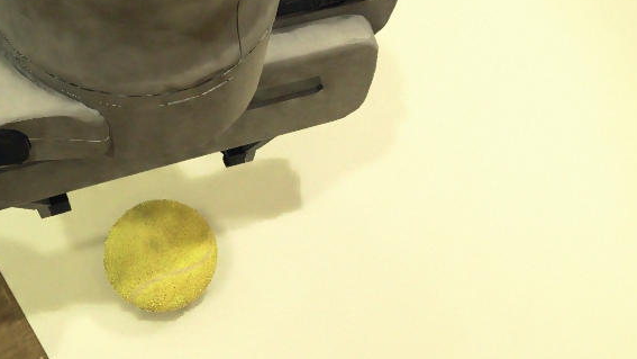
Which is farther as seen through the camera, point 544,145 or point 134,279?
point 544,145

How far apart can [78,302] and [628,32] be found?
46.1 centimetres

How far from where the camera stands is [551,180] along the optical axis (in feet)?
1.723

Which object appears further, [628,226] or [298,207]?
[628,226]

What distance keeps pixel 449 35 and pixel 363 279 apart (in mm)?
204

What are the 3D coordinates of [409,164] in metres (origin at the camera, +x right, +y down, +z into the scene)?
(0.063, -0.010, 0.509)

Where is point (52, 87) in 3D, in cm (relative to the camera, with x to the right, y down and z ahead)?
(-7.6, -2.6, 20.7)

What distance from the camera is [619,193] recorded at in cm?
53.2

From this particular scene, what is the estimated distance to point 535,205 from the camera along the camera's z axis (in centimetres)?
51.6

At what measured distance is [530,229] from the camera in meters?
0.508

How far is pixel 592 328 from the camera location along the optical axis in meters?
0.490

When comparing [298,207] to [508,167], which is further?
[508,167]

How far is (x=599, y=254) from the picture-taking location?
0.511 m

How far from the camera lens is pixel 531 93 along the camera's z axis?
55.0 centimetres

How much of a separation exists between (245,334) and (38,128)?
25.9 cm

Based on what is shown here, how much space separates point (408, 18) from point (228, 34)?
376 mm

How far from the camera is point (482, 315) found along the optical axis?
0.479m

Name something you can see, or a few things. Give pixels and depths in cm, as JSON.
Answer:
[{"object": "tennis ball", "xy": [144, 254], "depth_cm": 39.1}]
